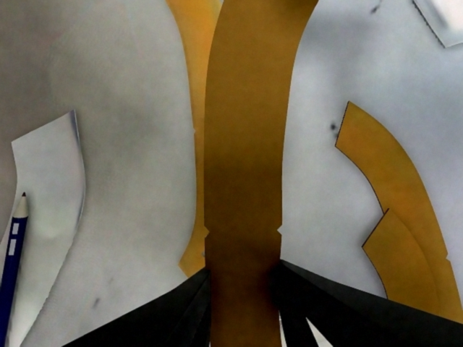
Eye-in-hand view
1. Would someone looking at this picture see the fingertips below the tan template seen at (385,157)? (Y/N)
Y
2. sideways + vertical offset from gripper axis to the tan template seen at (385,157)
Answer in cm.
9.0 cm right; 5.1 cm up
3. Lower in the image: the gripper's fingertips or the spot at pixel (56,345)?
The spot at pixel (56,345)
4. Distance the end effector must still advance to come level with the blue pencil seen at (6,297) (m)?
Approx. 0.051 m
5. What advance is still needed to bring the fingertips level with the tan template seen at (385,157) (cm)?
Approx. 4.1 cm
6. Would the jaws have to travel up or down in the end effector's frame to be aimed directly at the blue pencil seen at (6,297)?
Down
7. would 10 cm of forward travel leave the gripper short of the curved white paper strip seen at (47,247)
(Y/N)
N
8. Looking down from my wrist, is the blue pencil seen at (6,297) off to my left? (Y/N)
Y
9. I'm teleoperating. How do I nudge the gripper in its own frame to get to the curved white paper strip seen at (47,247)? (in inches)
5.5 in left; 0.6 in down; 2.2 in forward
